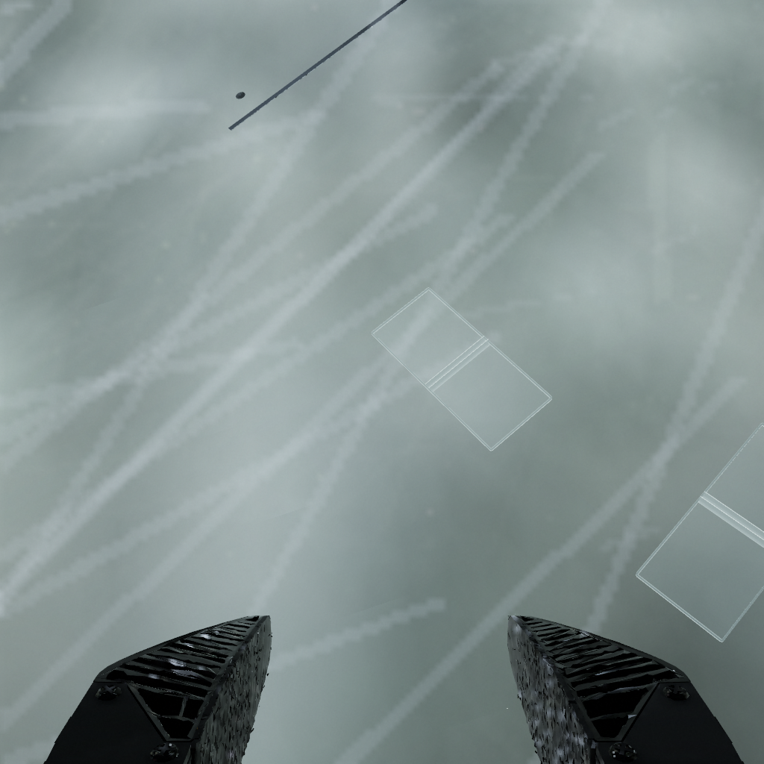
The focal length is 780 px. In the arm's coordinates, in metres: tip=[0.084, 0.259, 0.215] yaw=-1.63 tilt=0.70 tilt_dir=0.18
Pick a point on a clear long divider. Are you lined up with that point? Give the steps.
Clear long divider: at (462, 385)
Spot straight below the gripper: (461, 715)
Error right in the image: about 0.008 m
Error up in the image: about 0.178 m
Image right, in the arm's axes = (cos(yaw), sin(yaw)) = (cos(-1.63), sin(-1.63)) = (-0.059, -0.998)
Image up, in the arm's axes = (-sin(yaw), cos(yaw)) = (0.998, -0.059)
Move = error right * image right + error up * image up = 0.008 * (-0.059, -0.998) + 0.178 * (0.998, -0.059) = (0.177, -0.018) m
Goal = tip + move = (0.084, 0.259) + (0.177, -0.018) = (0.261, 0.241) m
Length of the move = sqrt(0.177^2 + (-0.018)^2) = 0.178 m
Lined up (within 0.02 m)? 0.178 >= 0.02, so no
